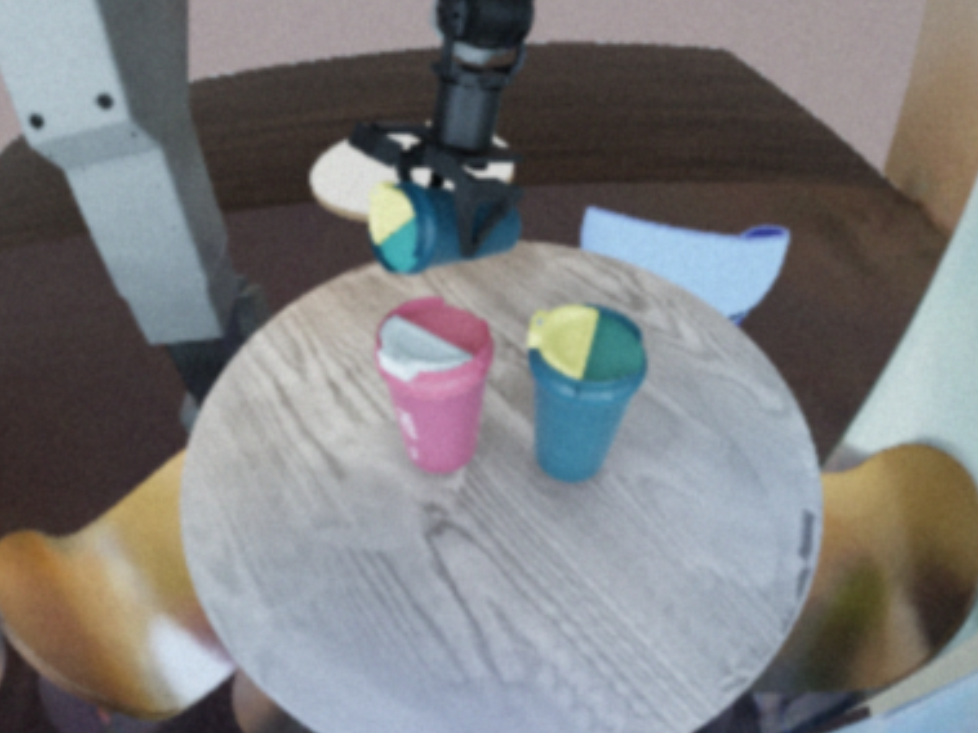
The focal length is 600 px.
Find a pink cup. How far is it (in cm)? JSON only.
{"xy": [427, 429], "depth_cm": 44.5}
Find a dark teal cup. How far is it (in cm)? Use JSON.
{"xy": [509, 228], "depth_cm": 57.0}
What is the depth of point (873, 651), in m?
0.547
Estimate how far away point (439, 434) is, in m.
0.449
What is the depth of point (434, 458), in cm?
47.5
